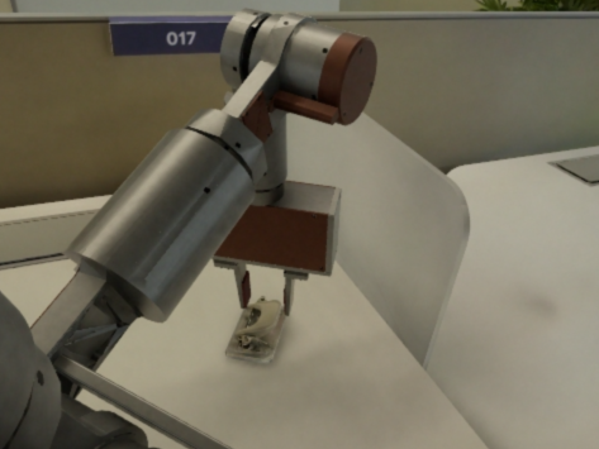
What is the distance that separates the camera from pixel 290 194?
0.55 m

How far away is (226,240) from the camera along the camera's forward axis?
1.903ft

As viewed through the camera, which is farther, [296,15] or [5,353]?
[296,15]

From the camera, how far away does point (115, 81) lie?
96.8 cm

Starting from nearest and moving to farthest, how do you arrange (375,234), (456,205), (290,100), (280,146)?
1. (290,100)
2. (280,146)
3. (456,205)
4. (375,234)

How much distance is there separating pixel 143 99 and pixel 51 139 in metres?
0.16

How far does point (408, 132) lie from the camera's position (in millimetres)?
1241

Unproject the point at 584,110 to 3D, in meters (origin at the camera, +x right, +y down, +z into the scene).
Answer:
(0.723, -0.290, 1.419)

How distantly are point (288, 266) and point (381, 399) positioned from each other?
0.19 meters

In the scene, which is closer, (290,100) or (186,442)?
(186,442)

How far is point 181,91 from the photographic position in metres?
1.02

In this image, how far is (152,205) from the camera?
13.40 inches

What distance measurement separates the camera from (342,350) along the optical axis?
692 millimetres

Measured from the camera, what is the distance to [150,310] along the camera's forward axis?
1.154 feet

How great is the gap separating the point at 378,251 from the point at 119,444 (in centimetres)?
52.2

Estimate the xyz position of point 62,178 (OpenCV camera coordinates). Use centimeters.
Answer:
(-40.4, -7.7, 100.9)

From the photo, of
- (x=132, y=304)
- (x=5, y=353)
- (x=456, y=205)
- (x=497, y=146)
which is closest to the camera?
(x=5, y=353)

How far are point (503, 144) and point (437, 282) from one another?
0.85m

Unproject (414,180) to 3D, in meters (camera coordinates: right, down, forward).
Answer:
(0.135, -0.052, 0.663)

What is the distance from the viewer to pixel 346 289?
0.81 meters

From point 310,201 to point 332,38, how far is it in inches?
6.84

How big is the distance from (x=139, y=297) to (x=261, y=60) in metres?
0.19

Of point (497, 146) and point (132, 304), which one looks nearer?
point (132, 304)
